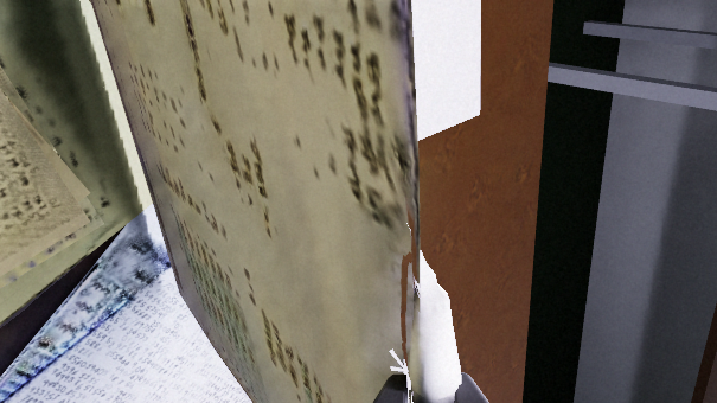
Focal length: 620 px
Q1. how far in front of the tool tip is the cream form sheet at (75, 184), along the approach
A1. 0.187 m.

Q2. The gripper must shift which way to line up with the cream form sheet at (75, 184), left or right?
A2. Left.

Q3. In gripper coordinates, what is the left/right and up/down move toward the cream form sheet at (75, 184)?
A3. Left 0.169 m and down 0.037 m.

